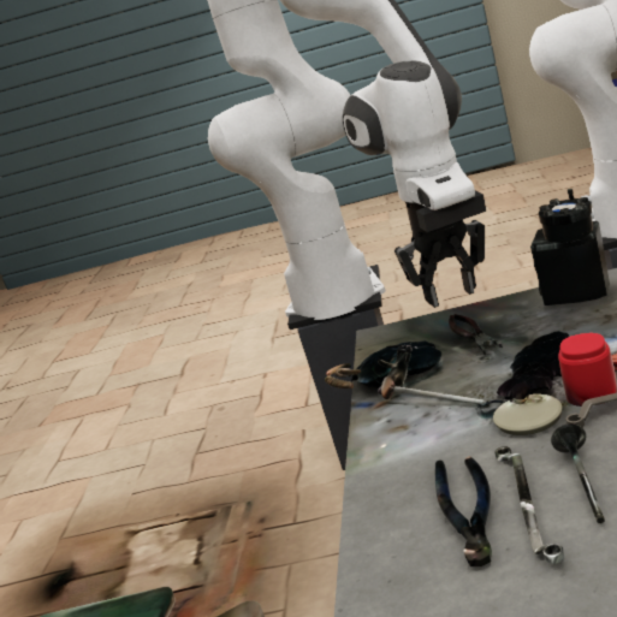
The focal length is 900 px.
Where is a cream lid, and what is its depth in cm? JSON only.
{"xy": [535, 405], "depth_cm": 110.5}
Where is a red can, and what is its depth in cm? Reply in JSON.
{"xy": [597, 366], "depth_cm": 106.6}
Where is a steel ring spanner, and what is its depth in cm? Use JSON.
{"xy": [532, 529], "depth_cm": 88.9}
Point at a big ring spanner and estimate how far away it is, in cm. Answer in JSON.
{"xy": [576, 417], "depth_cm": 106.2}
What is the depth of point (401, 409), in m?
1.206
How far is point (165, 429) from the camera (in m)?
2.025
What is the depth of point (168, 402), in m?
2.161
